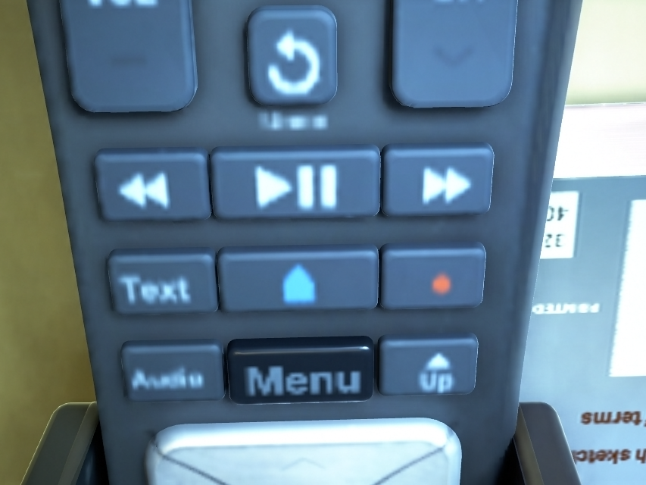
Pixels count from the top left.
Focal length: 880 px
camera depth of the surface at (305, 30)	72 millimetres
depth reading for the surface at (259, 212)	79 millimetres
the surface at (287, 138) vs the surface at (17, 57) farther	the surface at (17, 57)
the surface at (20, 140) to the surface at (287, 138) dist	84 millimetres
